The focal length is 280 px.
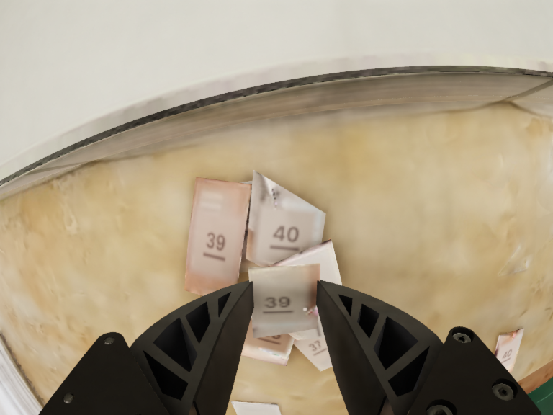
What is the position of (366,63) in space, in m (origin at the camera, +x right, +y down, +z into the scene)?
(0.026, -0.042, 0.072)

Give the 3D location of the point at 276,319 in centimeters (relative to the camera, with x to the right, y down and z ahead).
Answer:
(0.0, 4.8, 11.4)

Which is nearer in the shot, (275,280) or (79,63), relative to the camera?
(79,63)

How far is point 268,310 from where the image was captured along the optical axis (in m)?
0.112

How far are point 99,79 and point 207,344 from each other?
0.290 ft

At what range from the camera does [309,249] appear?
5.62 inches

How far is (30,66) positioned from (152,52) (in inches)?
2.46

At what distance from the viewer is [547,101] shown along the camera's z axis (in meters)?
0.122

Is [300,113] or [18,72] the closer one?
[18,72]

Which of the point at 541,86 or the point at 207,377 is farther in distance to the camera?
the point at 541,86

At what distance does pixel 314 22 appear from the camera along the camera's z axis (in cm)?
7.0

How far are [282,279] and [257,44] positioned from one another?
8.6cm

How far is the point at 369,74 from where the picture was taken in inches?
3.11

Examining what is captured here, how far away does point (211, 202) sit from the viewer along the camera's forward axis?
0.144m

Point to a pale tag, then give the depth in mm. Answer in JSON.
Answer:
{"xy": [295, 288], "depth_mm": 111}

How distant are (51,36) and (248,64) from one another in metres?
0.086

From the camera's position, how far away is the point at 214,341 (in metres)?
0.065

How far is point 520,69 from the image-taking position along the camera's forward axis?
0.072m
